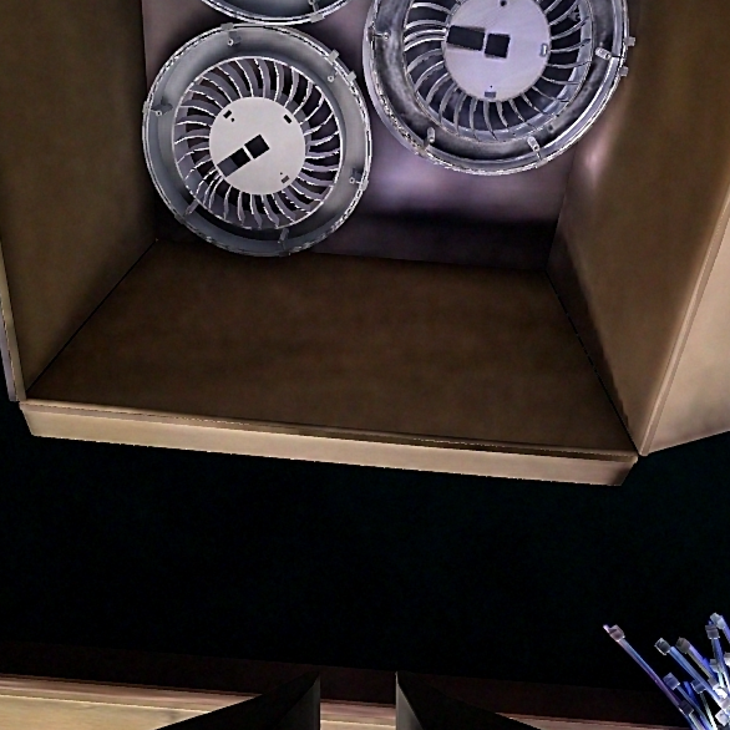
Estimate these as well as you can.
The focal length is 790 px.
point 470,65 to the grey fan housing at 598,9 dist: 3.6 in
camera proximity the grey fan housing at 598,9 vs point 711,675: point 711,675
camera range to point 417,0: 21.5 in
point 543,8 camera range: 21.5 in
point 540,237 or point 470,65 farther away: point 540,237
farther target (point 603,188, point 716,153): point 603,188
